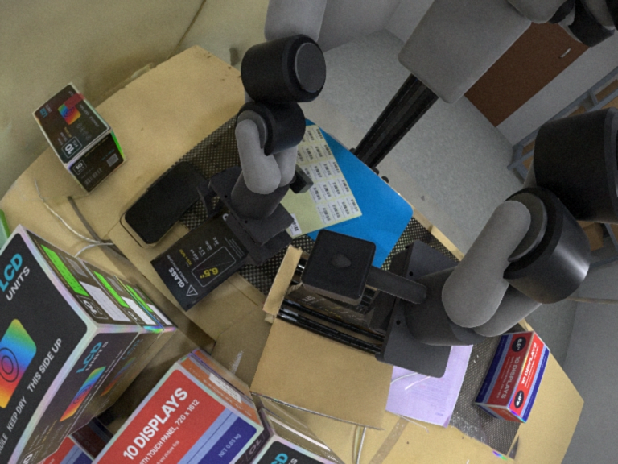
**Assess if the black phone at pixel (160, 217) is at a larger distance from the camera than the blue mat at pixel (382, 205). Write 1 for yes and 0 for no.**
0

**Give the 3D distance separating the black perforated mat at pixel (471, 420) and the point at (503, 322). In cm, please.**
51.0 centimetres

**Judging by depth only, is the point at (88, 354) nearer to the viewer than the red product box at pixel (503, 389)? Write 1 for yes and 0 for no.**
1

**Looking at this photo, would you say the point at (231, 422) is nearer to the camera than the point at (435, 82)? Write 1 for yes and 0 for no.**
1

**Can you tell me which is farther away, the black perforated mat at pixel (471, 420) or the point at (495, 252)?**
The black perforated mat at pixel (471, 420)

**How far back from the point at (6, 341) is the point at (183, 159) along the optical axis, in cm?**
36.8 centimetres

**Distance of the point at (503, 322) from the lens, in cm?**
14.6 centimetres

